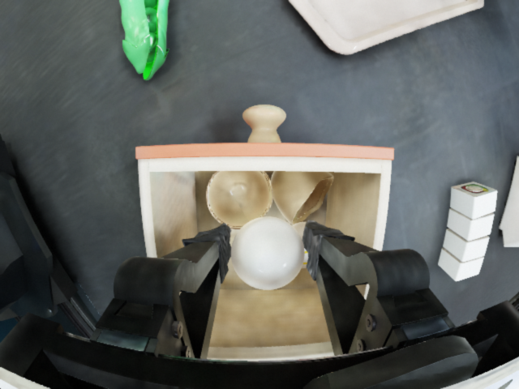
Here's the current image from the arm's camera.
My fingers vs the white block at (x=478, y=248): how far apart, left to right? -> 8.2 inches right.
how far do I still have to push forward to be even with the white block at (x=478, y=248) -> 1.0 inches.
